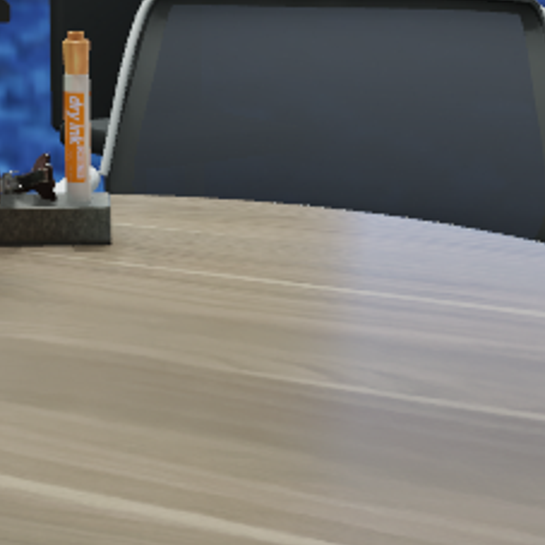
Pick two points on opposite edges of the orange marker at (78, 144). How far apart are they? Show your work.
Physical size: about 8.9 cm
Endpoints: (78, 75), (78, 201)
Size in the image = 201 - 75 = 126 px
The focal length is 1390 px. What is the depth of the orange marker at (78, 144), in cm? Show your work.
Distance = focal length * physical size / size in the image = 1390 * 8.9 / 126 = 98.2 cm
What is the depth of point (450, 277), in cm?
88.8
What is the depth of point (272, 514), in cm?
53.5
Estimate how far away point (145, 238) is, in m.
0.992
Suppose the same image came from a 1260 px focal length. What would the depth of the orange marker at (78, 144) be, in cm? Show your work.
Distance = focal length * physical size / size in the image = 1260 * 8.9 / 126 = 89.0 cm
